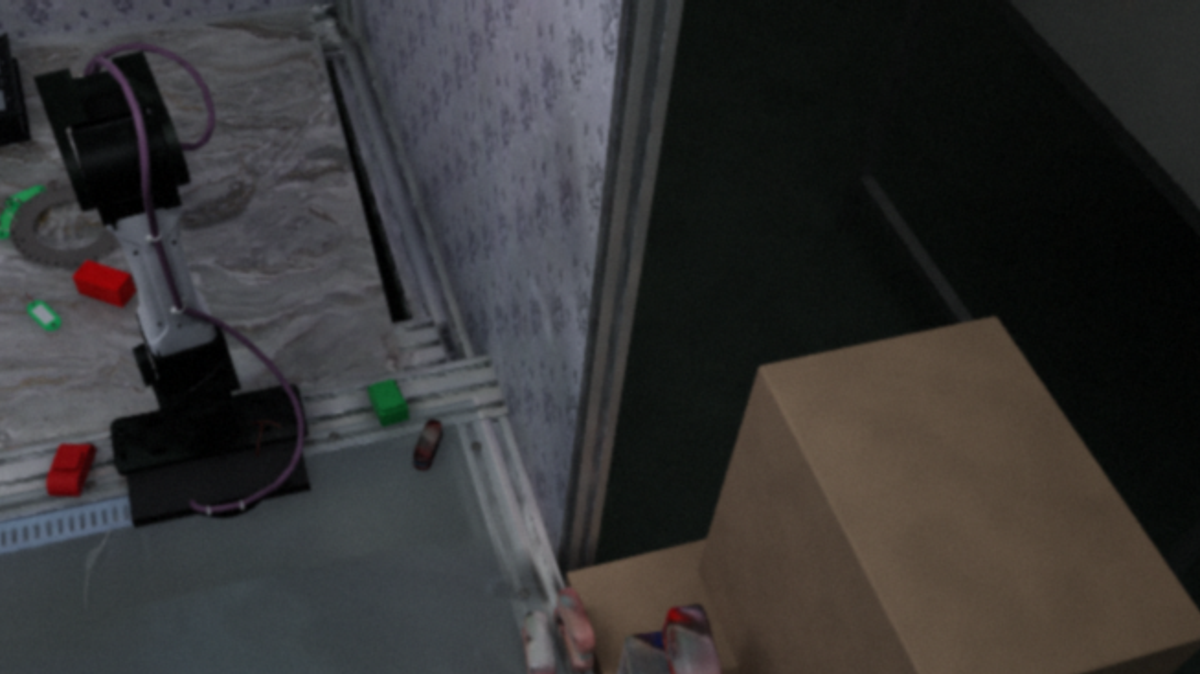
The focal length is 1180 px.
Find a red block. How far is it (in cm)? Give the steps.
Location: (70, 482)
Endpoints: (60, 495), (78, 444)
Size in pixels = √((78 - 60)² + (495 - 444)²) = 54 px
Physical size ≈ 5.9 cm
Distance from the camera = focal length × physical size / size in pixels = 1180 × 5.9 / 54 = 128.9 cm
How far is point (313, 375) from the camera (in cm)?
133.7
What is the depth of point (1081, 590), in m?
0.84
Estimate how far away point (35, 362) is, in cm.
132.7
